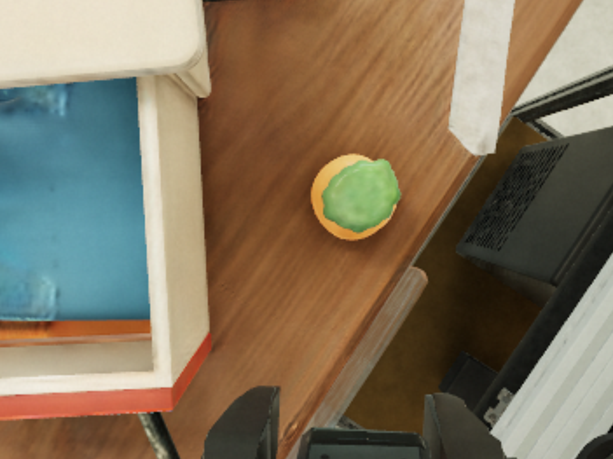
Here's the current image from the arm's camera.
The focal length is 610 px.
Q1. I need to know which is nearer the camera, the point at (327, 79) or the orange green toy near (343, 185).
A1. The orange green toy near (343, 185)

Q2. Depth to the point at (63, 6), please.
A2. 18cm

Q3. Of the point at (119, 245) and the point at (542, 81), is the latter farther from the camera? Yes or no?
A3. Yes

Q4. What's the range from the camera to the drawer near (175, 309)?
A4. 21cm

